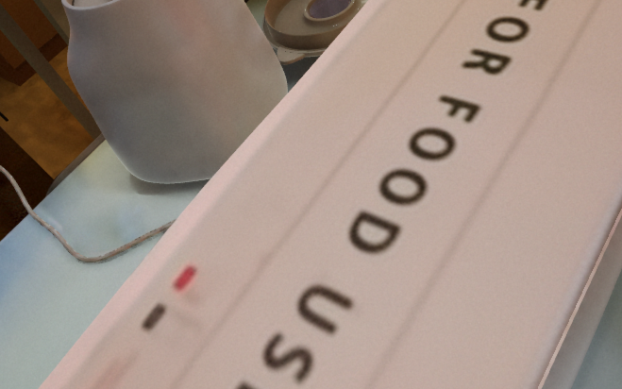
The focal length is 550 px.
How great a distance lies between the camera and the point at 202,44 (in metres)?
0.38

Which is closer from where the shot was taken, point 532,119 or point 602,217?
point 602,217

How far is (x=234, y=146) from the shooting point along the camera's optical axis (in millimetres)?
429

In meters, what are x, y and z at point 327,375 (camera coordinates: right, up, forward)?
(0.005, -0.057, 0.173)

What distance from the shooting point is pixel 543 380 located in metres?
0.16

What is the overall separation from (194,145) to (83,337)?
0.795 feet

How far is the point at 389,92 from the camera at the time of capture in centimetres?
24.1

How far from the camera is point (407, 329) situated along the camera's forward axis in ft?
0.58

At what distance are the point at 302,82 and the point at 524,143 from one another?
0.335 ft

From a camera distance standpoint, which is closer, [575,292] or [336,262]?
[575,292]

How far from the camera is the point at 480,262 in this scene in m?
0.18

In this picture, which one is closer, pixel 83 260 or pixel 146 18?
pixel 146 18

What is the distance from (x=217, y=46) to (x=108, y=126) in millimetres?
116

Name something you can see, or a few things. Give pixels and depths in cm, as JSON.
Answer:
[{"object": "power cord", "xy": [19, 191], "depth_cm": 52.7}, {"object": "white cling wrap box", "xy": [407, 195], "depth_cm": 20.8}]

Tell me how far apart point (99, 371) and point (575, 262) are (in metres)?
0.17

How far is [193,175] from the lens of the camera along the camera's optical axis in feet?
1.48

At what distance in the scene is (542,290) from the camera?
0.17 metres

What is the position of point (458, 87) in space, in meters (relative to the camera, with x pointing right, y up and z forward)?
(0.063, 0.046, 0.235)
